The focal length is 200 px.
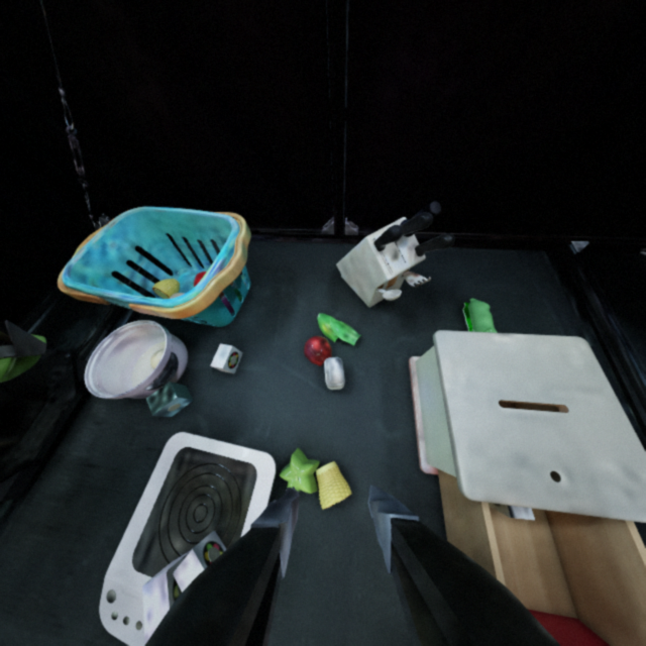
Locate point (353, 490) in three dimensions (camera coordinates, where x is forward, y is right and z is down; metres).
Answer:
(0.255, 0.039, 0.212)

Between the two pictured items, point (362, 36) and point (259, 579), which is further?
point (362, 36)

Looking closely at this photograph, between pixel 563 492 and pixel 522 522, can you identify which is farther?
pixel 522 522

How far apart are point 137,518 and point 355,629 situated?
0.865 feet

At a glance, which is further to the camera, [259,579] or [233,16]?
[233,16]

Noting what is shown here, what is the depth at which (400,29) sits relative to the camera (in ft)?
0.703

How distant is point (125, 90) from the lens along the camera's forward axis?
0.287 m

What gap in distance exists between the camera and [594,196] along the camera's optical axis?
325 millimetres

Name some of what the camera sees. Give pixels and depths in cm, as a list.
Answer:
- green block (174, 398): 28.7 cm
- blue basket (120, 243): 34.9 cm
- knife (381, 244): 24.8 cm
- pot (109, 365): 31.8 cm

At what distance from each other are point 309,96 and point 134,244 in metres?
0.376

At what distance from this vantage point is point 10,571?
0.246 m

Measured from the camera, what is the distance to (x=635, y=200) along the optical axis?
0.322m

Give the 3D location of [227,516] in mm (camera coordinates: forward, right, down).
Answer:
(226, -108, 218)

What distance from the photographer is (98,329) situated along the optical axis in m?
0.375

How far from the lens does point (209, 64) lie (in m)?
0.254

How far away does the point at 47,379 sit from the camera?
32.1 cm

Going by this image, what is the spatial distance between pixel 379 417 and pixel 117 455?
0.386 metres

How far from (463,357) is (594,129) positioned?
0.355 metres
